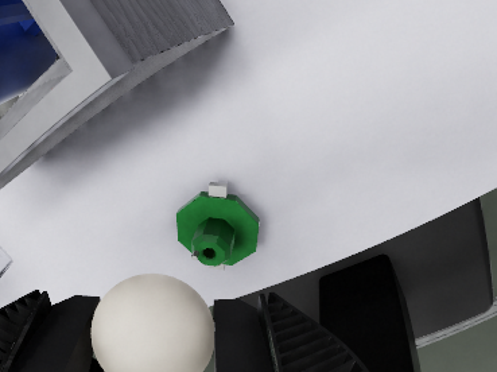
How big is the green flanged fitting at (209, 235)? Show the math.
True size ~ 4.8 cm
Edges: (190, 251), (246, 206)
Size in pixels = sqrt((246 - 190)**2 + (251 - 206)**2) = 72 px
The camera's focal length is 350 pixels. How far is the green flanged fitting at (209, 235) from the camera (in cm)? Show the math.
Distance = focal length * true size / size in pixels = 350 * 4.8 / 72 = 23.3 cm
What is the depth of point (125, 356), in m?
0.086
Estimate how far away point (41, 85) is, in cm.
6.6
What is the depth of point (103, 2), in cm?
6.4
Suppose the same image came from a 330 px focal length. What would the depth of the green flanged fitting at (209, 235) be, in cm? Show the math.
Distance = focal length * true size / size in pixels = 330 * 4.8 / 72 = 22.0 cm
